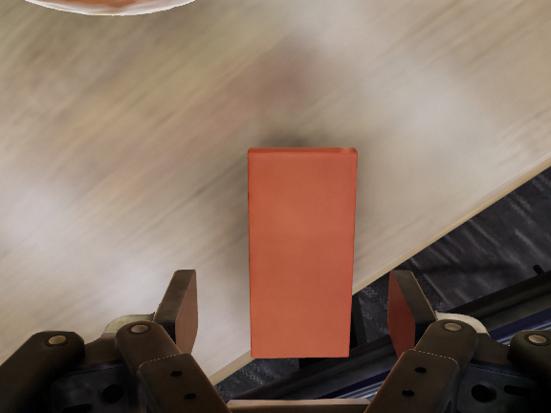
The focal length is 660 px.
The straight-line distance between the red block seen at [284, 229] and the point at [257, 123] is 48 mm.
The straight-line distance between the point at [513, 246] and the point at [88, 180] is 1201 mm.
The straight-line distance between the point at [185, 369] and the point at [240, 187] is 132 mm.
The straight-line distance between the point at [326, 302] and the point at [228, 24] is 105 mm.
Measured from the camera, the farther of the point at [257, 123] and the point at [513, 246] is the point at [513, 246].
